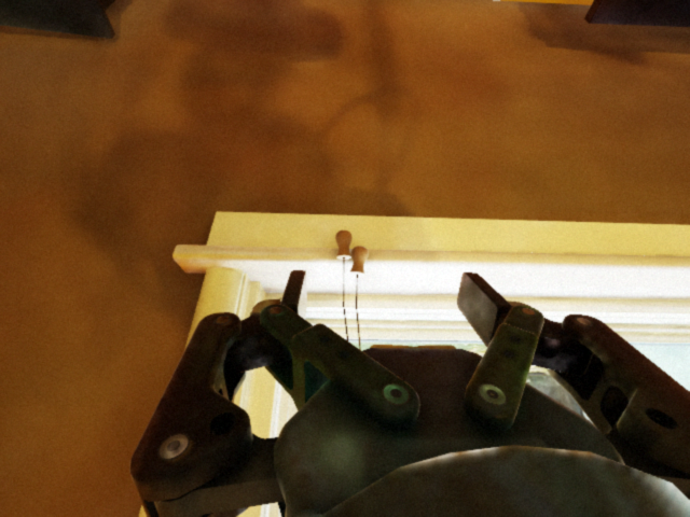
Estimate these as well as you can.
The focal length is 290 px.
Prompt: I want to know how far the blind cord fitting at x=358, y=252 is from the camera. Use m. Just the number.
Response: 0.314

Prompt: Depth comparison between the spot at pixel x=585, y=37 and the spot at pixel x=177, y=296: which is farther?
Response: spot at pixel x=585, y=37

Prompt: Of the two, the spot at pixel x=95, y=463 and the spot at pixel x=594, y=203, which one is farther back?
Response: spot at pixel x=594, y=203

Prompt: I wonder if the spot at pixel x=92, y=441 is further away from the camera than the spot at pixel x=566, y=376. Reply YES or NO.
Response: YES

